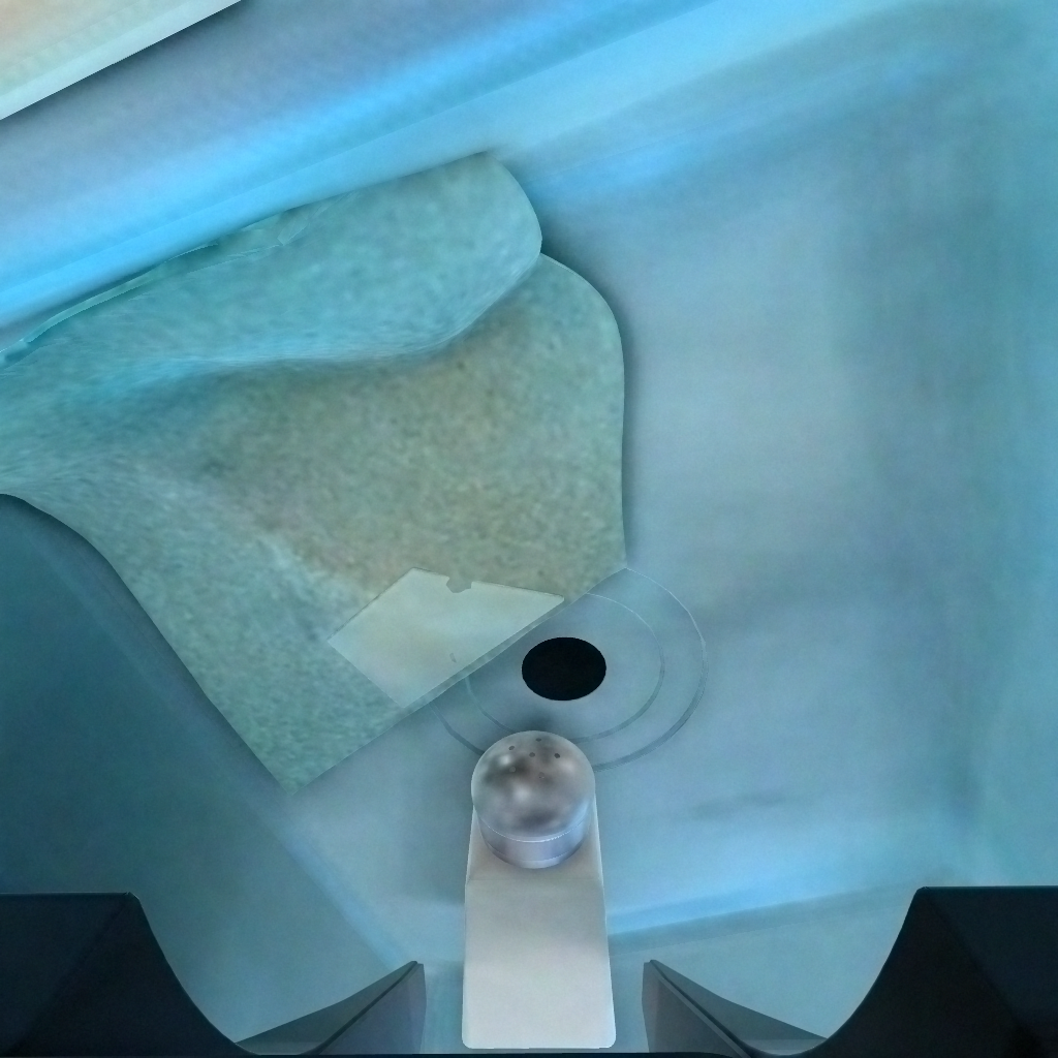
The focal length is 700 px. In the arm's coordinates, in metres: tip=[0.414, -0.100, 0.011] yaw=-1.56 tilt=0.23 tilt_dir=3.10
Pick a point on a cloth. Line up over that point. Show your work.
Cloth: pixel (376, 527)
Spot straight below the gripper: (533, 947)
Error right in the image: about -0.027 m
Error up in the image: about 0.087 m
Image right, in the arm's axes = (cos(yaw), sin(yaw)) = (cos(-1.56), sin(-1.56)) = (0.011, -1.000)
Image up, in the arm's axes = (-sin(yaw), cos(yaw)) = (1.000, 0.011)
Move = error right * image right + error up * image up = -0.027 * (0.011, -1.000) + 0.087 * (1.000, 0.011) = (0.087, 0.028) m
New position = tip + move = (0.414, -0.100) + (0.087, 0.028) = (0.501, -0.072) m
Length of the move = sqrt(0.087^2 + 0.028^2) = 0.091 m
Already lined up (within 0.02 m)? 0.091 >= 0.02, so no
